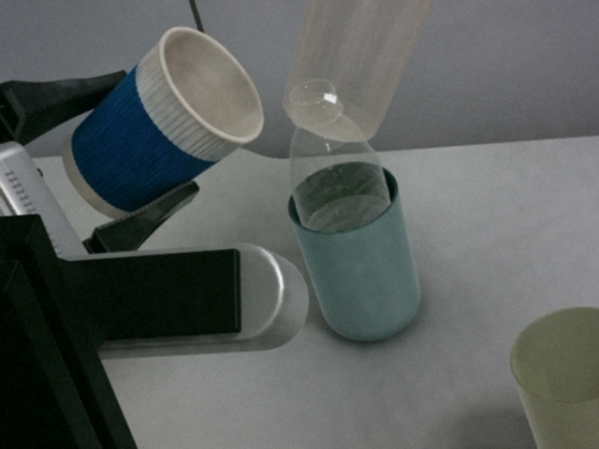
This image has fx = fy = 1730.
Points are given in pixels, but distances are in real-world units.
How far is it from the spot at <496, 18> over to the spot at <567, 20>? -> 0.05 m
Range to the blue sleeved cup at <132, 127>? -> 0.89 m
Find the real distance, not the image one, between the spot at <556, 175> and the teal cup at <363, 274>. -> 0.21 m
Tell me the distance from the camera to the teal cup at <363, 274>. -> 1.10 m
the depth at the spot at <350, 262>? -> 1.09 m
